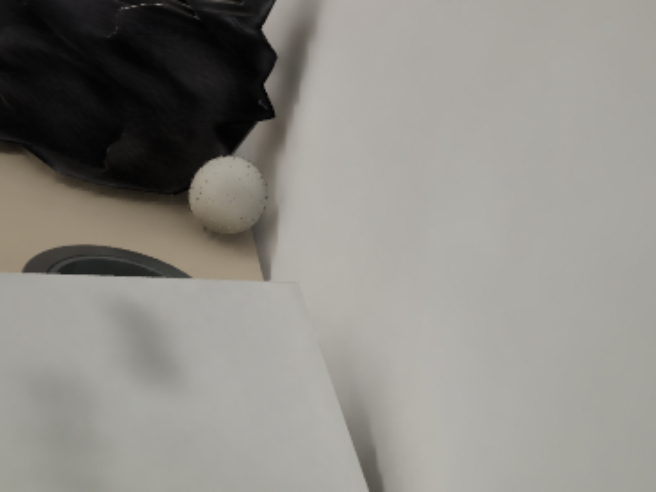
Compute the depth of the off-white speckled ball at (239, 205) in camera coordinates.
43.9 cm from the camera.
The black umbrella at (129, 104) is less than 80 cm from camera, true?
Yep.
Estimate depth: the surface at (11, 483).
19.8 cm.
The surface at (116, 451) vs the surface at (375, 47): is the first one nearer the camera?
Yep.
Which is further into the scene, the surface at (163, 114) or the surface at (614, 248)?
The surface at (163, 114), I'd say.
